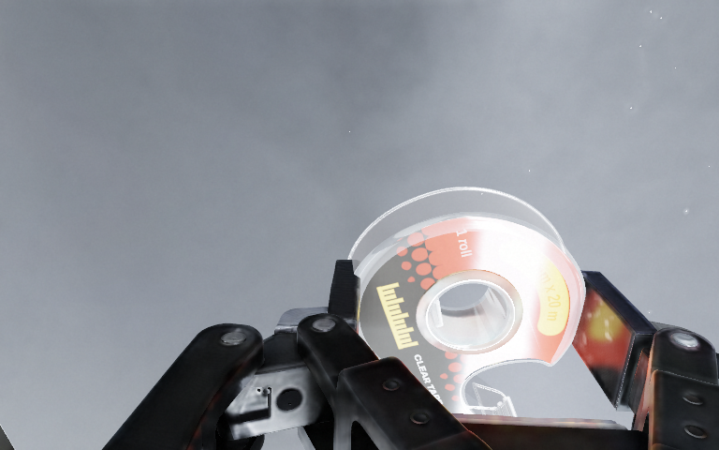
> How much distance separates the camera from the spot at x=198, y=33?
205 mm.
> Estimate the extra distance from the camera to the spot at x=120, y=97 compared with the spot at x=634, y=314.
87 mm.
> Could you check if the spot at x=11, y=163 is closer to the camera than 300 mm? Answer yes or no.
Yes.
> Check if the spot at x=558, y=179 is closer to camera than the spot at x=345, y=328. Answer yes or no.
No.
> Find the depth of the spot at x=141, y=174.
237 mm.
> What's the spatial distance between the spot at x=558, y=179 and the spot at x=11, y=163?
237 mm.
